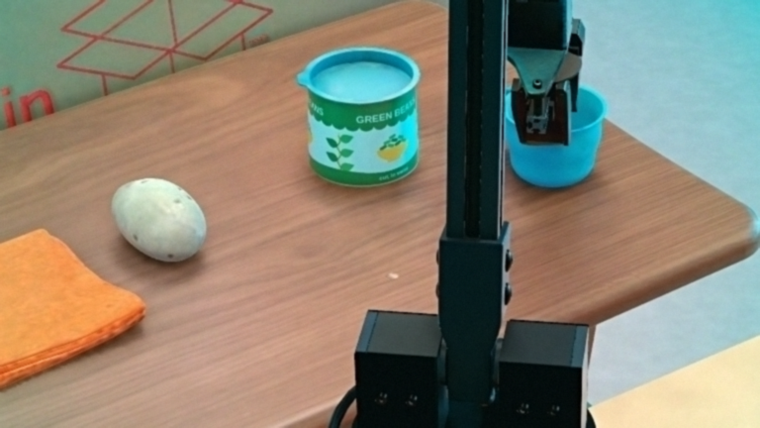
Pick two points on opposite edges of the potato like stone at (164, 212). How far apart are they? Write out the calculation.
True size ≈ 4.0 cm
Edge pixels: (132, 245), (185, 192)
Size in pixels = √((185 - 132)² + (245 - 192)²) = 75 px
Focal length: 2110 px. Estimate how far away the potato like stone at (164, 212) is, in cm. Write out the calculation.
Depth = focal length × true size / size in pixels = 2110 × 4.0 / 75 = 112.5 cm
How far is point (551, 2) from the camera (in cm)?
107.6
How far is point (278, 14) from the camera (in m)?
1.343
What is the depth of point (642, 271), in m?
1.107
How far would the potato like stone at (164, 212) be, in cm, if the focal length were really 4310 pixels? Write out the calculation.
Depth = focal length × true size / size in pixels = 4310 × 4.0 / 75 = 229.9 cm
